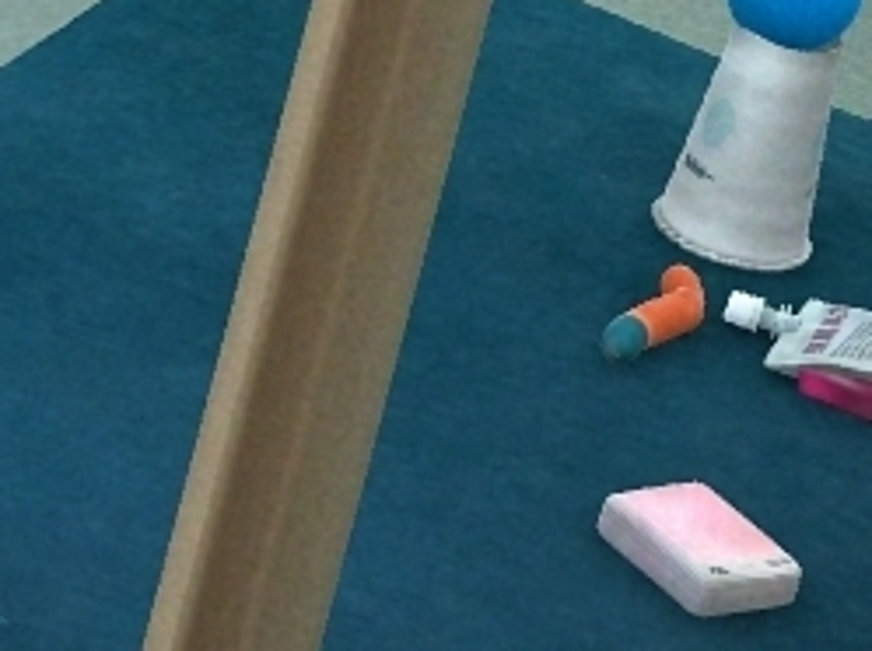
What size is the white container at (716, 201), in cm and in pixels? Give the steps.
Real size ≈ 11.0 cm
Edges: (726, 265), (761, 38)
Apparent size = √((761 − 726)² + (265 − 38)²) = 230 px
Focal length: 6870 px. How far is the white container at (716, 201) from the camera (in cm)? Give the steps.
Depth = focal length × real size ÷ apparent size = 6870 × 11.0 ÷ 230 = 328.6 cm
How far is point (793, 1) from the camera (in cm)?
315.0
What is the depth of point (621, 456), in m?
2.993
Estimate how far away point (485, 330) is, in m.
3.076
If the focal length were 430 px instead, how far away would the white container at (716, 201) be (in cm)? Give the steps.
Depth = focal length × real size ÷ apparent size = 430 × 11.0 ÷ 230 = 20.6 cm
